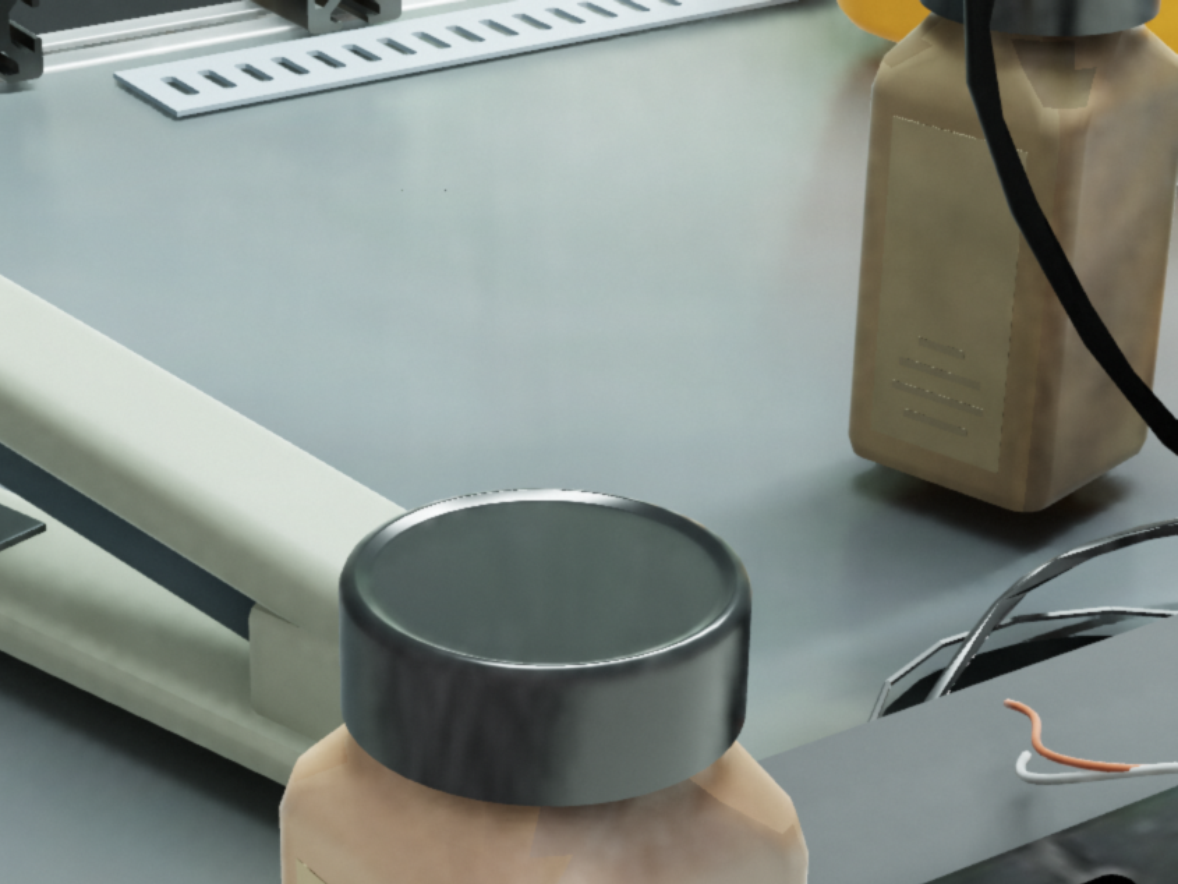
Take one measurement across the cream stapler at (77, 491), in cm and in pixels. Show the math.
Actual span ~ 5.5 cm
Edge pixels: (2, 650), (142, 357)
Span in the image = sqrt((142 - 2)**2 + (650 - 357)**2) = 325 px
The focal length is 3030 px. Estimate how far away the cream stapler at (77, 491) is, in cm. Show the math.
Depth = focal length * actual span / span in the image = 3030 * 5.5 / 325 = 51.3 cm
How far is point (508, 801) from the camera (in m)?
0.301
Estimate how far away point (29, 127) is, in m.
0.770
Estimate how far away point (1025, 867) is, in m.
0.434
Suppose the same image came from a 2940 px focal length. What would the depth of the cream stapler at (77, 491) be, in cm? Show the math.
Depth = focal length * actual span / span in the image = 2940 * 5.5 / 325 = 49.8 cm
